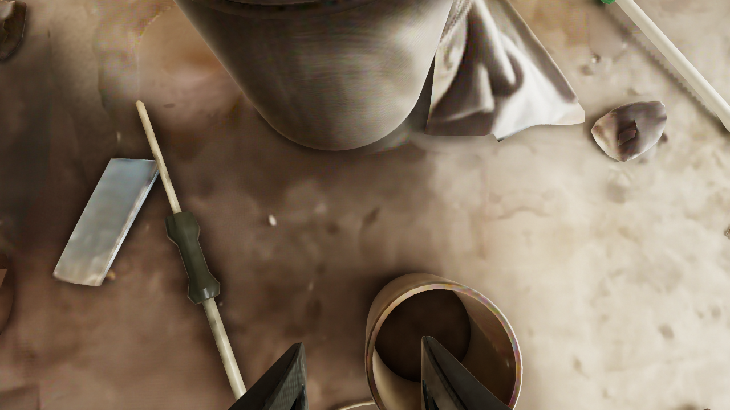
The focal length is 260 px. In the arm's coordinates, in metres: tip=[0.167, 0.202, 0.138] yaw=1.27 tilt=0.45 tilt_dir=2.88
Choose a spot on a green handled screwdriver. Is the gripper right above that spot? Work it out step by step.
Green handled screwdriver: pixel (693, 74)
Spot straight below the gripper: (364, 315)
Offset right in the picture: about 0.206 m
Offset up in the picture: about 0.130 m
Picture right, in the arm's axes = (cos(yaw), sin(yaw)) = (cos(1.27), sin(1.27)) = (0.296, 0.955)
Picture up, in the arm's axes = (-sin(yaw), cos(yaw)) = (-0.955, 0.296)
Move = offset right * picture right + offset up * picture up = 0.206 * (0.296, 0.955) + 0.130 * (-0.955, 0.296) = (-0.063, 0.235) m
Target = tip + move = (0.167, 0.202) + (-0.063, 0.235) = (0.104, 0.437) m
Distance to move = sqrt((-0.063)^2 + 0.235^2) = 0.243 m
Lined up (within 0.02 m)? 0.243 >= 0.02, so no
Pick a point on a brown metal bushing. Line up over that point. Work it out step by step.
Brown metal bushing: pixel (503, 353)
Spot straight below the gripper: (364, 315)
Offset right in the picture: about 0.057 m
Offset up in the picture: about -0.009 m
Picture right, in the arm's axes = (cos(yaw), sin(yaw)) = (cos(1.27), sin(1.27)) = (0.296, 0.955)
Picture up, in the arm's axes = (-sin(yaw), cos(yaw)) = (-0.955, 0.296)
Move = offset right * picture right + offset up * picture up = 0.057 * (0.296, 0.955) + (-0.009) * (-0.955, 0.296) = (0.025, 0.052) m
Target = tip + move = (0.167, 0.202) + (0.025, 0.052) = (0.192, 0.254) m
Distance to move = sqrt(0.025^2 + 0.052^2) = 0.058 m
Lined up before the move (within 0.02 m)? 0.058 >= 0.02, so no
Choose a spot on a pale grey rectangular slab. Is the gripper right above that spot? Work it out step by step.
Pale grey rectangular slab: pixel (90, 266)
Spot straight below the gripper: (364, 315)
Offset right in the picture: about -0.152 m
Offset up in the picture: about 0.034 m
Picture right, in the arm's axes = (cos(yaw), sin(yaw)) = (cos(1.27), sin(1.27)) = (0.296, 0.955)
Picture up, in the arm's axes = (-sin(yaw), cos(yaw)) = (-0.955, 0.296)
Move = offset right * picture right + offset up * picture up = -0.152 * (0.296, 0.955) + 0.034 * (-0.955, 0.296) = (-0.077, -0.135) m
Target = tip + move = (0.167, 0.202) + (-0.077, -0.135) = (0.090, 0.067) m
Distance to move = sqrt((-0.077)^2 + (-0.135)^2) = 0.155 m
Lined up (within 0.02 m)? 0.155 >= 0.02, so no
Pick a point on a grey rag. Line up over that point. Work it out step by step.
Grey rag: pixel (507, 61)
Spot straight below the gripper: (364, 315)
Offset right in the picture: about 0.082 m
Offset up in the picture: about 0.129 m
Picture right, in the arm's axes = (cos(yaw), sin(yaw)) = (cos(1.27), sin(1.27)) = (0.296, 0.955)
Picture up, in the arm's axes = (-sin(yaw), cos(yaw)) = (-0.955, 0.296)
Move = offset right * picture right + offset up * picture up = 0.082 * (0.296, 0.955) + 0.129 * (-0.955, 0.296) = (-0.099, 0.116) m
Target = tip + move = (0.167, 0.202) + (-0.099, 0.116) = (0.068, 0.318) m
Distance to move = sqrt((-0.099)^2 + 0.116^2) = 0.153 m
Lined up before the move (within 0.02 m)? 0.153 >= 0.02, so no
